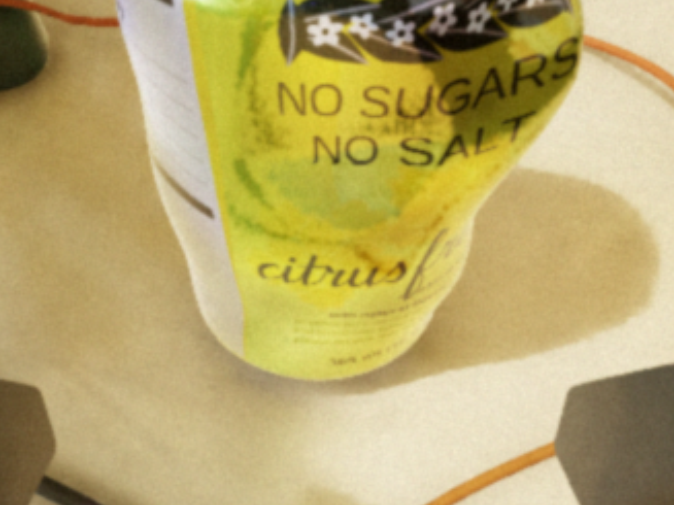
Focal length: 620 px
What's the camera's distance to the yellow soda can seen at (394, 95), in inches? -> 3.6 inches
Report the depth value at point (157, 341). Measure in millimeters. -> 168 millimeters
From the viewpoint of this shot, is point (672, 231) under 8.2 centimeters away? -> Nope
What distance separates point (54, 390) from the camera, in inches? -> 6.2 inches
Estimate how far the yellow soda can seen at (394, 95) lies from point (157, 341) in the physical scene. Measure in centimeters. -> 10.6 centimeters
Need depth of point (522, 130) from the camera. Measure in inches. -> 4.2 inches
